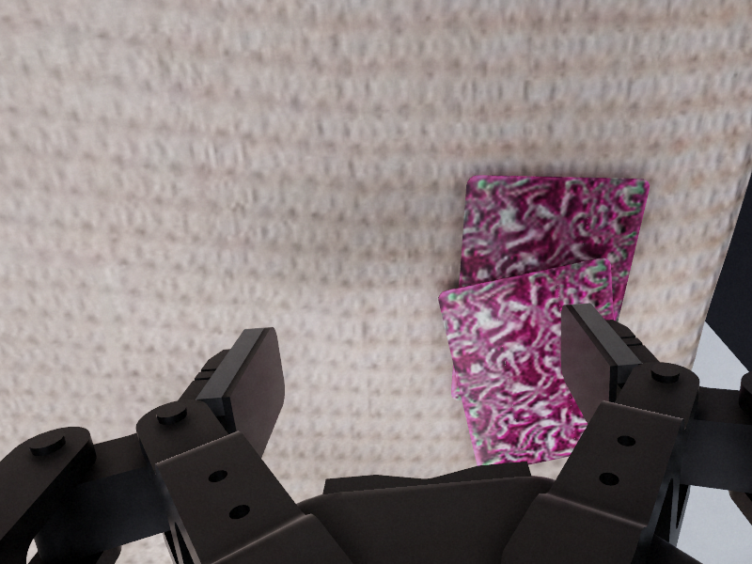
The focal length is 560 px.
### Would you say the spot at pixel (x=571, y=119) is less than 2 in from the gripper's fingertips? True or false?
false

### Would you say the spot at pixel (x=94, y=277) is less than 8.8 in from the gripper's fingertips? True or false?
true

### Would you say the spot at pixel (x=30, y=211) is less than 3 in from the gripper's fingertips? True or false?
false

